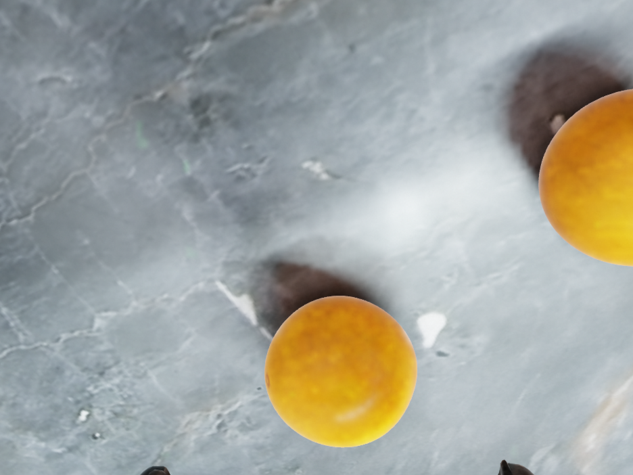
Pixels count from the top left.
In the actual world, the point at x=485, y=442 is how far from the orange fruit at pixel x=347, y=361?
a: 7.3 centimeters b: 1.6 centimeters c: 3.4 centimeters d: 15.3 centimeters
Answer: a
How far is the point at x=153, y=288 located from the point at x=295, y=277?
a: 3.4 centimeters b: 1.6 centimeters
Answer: a
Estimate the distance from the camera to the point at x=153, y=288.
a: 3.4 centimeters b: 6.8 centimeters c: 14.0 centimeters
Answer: c
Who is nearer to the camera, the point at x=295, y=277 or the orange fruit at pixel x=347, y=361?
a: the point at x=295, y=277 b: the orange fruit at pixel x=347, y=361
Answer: b
